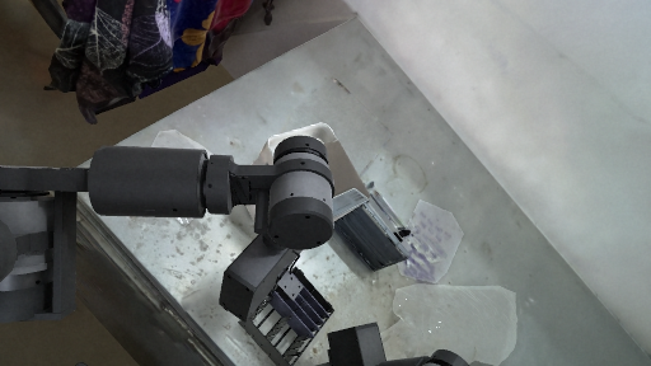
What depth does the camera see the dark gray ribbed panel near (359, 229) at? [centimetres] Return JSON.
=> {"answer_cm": 88.4}
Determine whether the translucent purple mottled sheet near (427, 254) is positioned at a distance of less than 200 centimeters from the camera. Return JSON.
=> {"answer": true}
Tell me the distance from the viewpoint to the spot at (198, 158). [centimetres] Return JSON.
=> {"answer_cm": 38.1}
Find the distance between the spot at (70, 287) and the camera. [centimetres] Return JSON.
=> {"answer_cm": 39.9}
